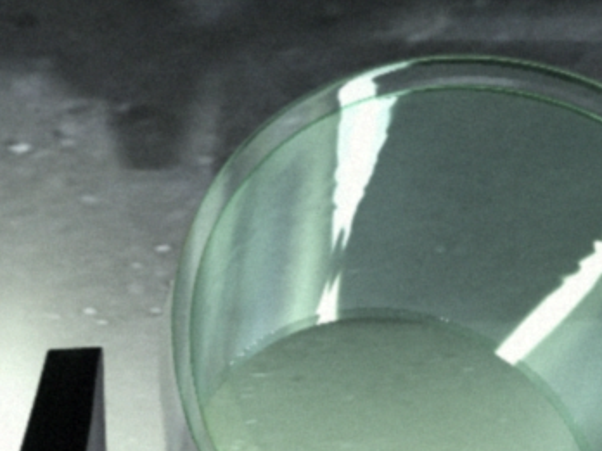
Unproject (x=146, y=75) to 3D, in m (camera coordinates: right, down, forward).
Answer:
(-0.021, -0.021, 0.163)

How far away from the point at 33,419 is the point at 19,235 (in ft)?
0.245

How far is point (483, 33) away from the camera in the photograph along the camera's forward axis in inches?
6.26

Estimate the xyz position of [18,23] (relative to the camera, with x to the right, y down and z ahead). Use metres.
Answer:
(-0.036, -0.026, 0.151)

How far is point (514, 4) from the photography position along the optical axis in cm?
15.4

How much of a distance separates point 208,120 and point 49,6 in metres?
0.034

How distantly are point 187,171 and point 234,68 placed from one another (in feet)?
0.095

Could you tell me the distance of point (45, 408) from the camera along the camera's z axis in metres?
0.136

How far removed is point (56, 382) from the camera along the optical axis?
14.1 centimetres

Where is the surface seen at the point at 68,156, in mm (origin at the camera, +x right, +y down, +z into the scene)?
(-35, -11, 181)

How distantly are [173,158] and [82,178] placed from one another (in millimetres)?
16

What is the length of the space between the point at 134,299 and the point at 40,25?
88mm

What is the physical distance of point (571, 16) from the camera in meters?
0.157

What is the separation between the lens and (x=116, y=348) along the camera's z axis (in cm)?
25.2

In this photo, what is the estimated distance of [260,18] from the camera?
15.3 centimetres

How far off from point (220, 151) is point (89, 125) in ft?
0.068

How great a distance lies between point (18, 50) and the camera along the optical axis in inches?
6.15

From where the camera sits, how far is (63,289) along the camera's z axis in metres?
0.224
